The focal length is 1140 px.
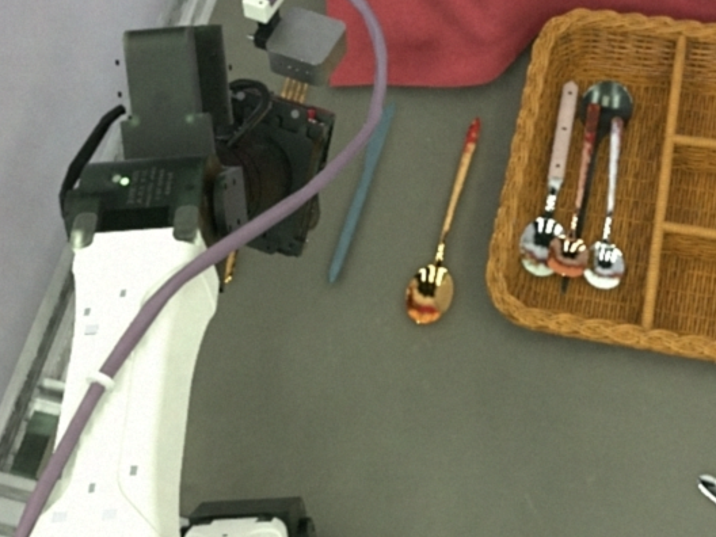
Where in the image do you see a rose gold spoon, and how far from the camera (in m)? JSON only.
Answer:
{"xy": [574, 251], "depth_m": 0.944}

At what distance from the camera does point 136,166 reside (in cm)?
59.1

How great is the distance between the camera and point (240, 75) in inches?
42.64

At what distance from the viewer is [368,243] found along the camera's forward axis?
0.99m

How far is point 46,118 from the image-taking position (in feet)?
3.31

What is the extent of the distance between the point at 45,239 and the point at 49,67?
0.16m

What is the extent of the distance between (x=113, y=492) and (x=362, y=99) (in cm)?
63.8

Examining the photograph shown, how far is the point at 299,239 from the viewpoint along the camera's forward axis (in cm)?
75.7

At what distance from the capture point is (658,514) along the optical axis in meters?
0.86

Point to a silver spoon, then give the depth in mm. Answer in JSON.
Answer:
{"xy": [605, 277], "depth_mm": 937}

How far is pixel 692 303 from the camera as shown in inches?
36.37

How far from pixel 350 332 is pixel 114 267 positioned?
425mm

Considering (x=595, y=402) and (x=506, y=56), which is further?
(x=506, y=56)

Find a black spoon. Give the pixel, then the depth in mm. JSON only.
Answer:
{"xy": [609, 94], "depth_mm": 1005}

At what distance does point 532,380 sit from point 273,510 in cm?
27.8

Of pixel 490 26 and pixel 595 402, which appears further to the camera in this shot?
pixel 490 26

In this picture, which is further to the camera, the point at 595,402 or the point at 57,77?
the point at 57,77

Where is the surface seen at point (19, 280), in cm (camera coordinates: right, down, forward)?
(-29.9, 1.0, 101.7)

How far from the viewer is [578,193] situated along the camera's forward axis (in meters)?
0.95

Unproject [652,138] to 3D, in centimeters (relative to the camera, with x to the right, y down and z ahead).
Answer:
(25.8, -11.3, 99.2)
